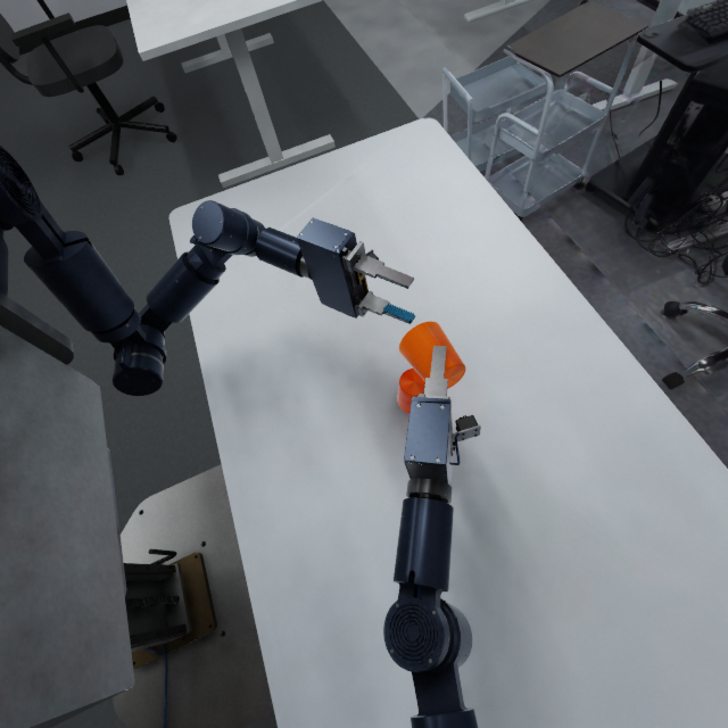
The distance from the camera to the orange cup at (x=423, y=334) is 55.0cm.
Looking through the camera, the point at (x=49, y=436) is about 34.8cm away.
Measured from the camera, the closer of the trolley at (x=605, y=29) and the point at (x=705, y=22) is the point at (x=705, y=22).
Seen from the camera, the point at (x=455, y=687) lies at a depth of 39.0cm.
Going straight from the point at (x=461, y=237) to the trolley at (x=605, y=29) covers 110.6cm.
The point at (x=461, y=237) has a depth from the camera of 95.7cm.
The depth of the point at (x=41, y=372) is 37.3cm.
